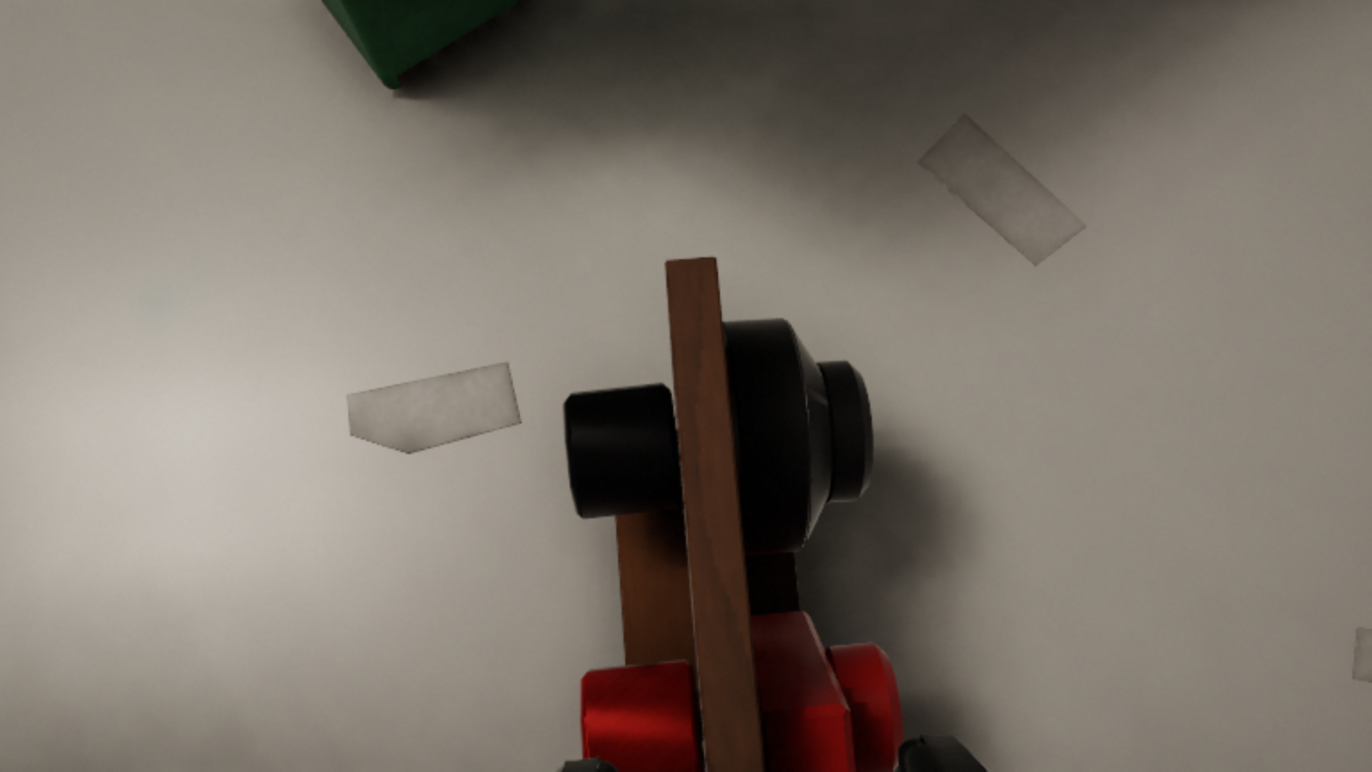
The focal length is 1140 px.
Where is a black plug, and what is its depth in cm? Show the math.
Pixel: (624, 433)
Opposite edges: (615, 387), (629, 514)
Size in the image = √((629 − 615)² + (514 − 387)²) = 128 px
True size ≈ 1.7 cm
Distance from the camera = focal length × true size / size in the image = 1140 × 1.7 / 128 = 15.1 cm
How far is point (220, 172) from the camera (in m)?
0.21
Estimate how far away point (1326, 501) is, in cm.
19.8
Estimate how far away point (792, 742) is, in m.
0.13
